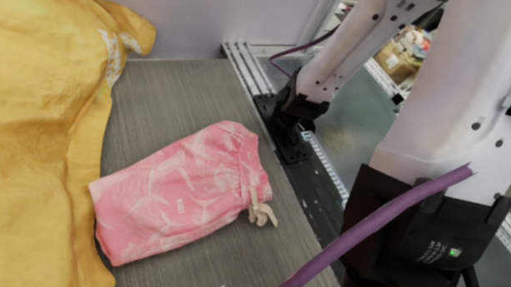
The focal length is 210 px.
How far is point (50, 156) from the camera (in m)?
0.296
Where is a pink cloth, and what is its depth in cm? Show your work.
Position in the image: (167, 199)
Endpoints: (94, 211), (263, 170)
Size in pixels = sqrt((263 - 94)^2 + (211 - 170)^2) = 174 px
Actual size ≈ 26.8 cm
Distance from the camera = focal length * actual size / size in pixels = 210 * 26.8 / 174 = 32.3 cm
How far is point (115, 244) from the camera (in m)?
0.283
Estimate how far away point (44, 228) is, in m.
0.231
